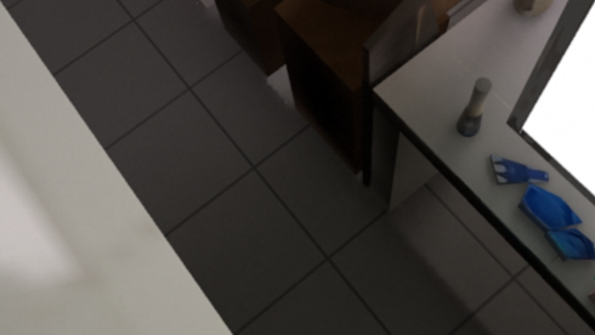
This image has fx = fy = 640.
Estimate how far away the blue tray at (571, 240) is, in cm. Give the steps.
Real size ≈ 7.7 cm
Opposite edges: (552, 247), (593, 243)
Size in the image = √((593 - 552)² + (247 - 243)²) = 41 px
Distance = focal length × real size / size in the image = 640 × 7.7 / 41 = 120.2 cm
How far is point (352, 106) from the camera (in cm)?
165.5
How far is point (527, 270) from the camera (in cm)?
195.9
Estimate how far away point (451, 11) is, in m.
2.369
